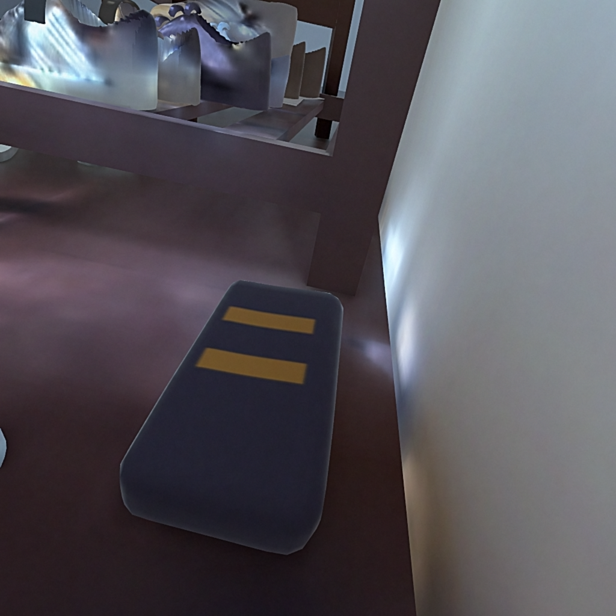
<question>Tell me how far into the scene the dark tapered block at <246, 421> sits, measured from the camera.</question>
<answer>170 mm</answer>
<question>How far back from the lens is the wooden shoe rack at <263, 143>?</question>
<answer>295 mm</answer>
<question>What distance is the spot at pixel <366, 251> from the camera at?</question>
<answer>333 mm</answer>
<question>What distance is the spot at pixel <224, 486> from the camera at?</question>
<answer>146 mm</answer>
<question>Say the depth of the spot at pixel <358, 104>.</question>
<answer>272 mm</answer>
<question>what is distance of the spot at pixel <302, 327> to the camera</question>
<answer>234 mm</answer>
